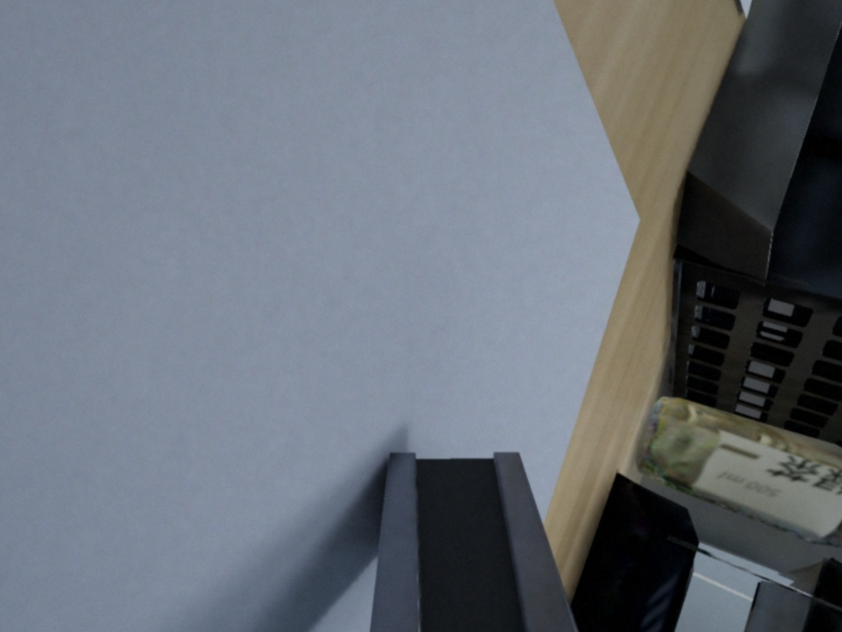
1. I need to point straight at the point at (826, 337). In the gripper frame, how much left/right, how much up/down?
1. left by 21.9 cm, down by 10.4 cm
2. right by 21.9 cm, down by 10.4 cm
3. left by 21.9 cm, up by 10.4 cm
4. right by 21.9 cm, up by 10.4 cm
2
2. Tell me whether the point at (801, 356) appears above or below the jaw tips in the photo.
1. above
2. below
1
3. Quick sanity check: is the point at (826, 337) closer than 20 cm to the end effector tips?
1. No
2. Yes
1
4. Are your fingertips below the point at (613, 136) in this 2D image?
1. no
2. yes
2
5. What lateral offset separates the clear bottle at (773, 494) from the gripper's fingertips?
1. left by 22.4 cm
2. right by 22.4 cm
2
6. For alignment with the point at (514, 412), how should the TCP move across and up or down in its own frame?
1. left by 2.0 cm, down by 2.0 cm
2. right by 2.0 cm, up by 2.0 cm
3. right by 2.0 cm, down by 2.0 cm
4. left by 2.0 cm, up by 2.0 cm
3
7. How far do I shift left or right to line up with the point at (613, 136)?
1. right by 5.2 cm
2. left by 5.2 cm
1
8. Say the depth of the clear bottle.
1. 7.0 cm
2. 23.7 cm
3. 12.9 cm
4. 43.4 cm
4
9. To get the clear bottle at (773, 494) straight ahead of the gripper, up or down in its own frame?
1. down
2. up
1
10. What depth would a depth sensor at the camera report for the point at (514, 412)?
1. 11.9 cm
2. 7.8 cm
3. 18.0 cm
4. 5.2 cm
3
